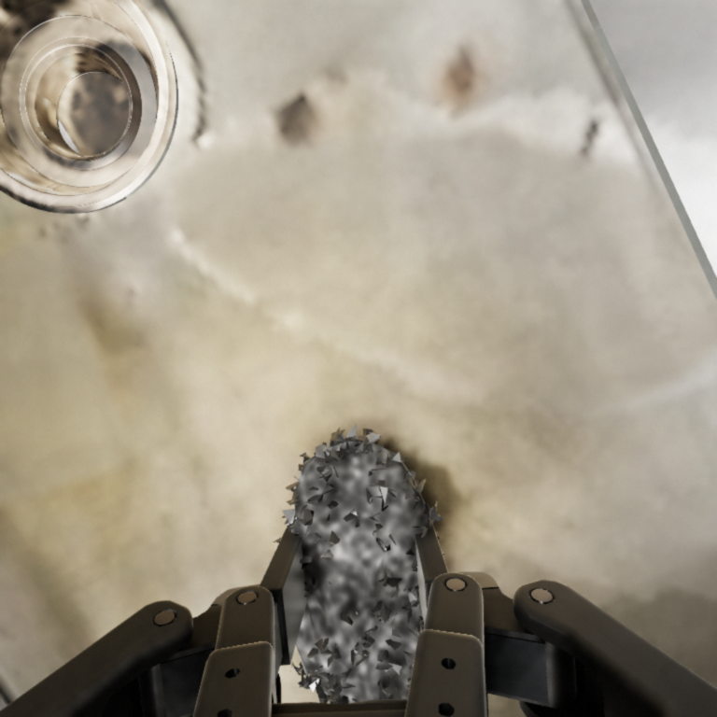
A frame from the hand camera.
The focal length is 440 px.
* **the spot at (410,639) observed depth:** 13.7 cm
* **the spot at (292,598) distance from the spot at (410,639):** 4.2 cm
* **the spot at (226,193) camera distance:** 14.6 cm
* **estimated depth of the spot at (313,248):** 14.6 cm
